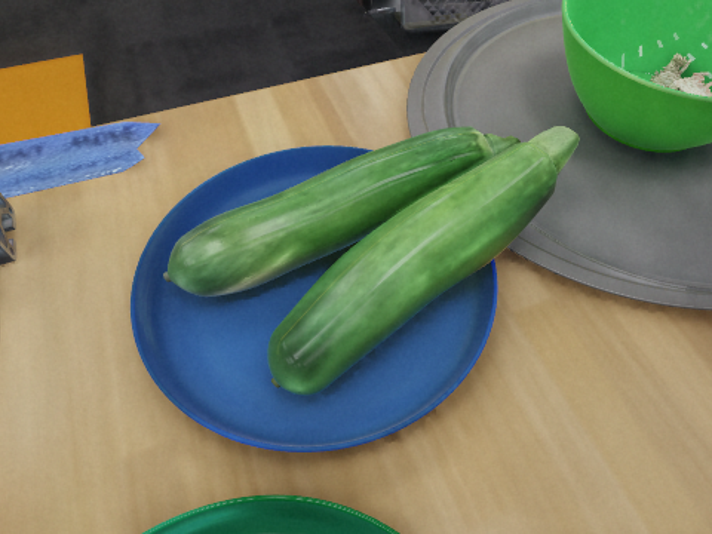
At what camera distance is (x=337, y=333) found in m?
0.229

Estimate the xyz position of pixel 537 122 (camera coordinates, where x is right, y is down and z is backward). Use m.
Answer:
(0.129, -0.103, -0.366)

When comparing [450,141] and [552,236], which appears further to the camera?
[552,236]

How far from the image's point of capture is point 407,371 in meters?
0.256

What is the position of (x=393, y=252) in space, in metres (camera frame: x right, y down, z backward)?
(0.017, -0.006, -0.236)

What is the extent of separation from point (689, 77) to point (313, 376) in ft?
1.123

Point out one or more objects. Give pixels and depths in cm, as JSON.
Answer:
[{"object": "green zucchini", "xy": [429, 264], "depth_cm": 23.8}]

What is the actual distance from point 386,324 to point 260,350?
70mm

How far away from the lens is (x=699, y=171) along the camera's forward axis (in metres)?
0.335

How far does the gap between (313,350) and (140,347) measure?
0.083 m

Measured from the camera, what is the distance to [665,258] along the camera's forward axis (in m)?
0.295

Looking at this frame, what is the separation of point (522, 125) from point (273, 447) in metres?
0.273

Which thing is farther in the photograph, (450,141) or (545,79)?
(545,79)

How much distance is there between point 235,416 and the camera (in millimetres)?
246

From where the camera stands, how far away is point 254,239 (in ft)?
0.851

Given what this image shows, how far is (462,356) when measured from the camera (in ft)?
0.839

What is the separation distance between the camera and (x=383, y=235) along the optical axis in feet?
0.797

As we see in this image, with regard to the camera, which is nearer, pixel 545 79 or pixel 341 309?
pixel 341 309
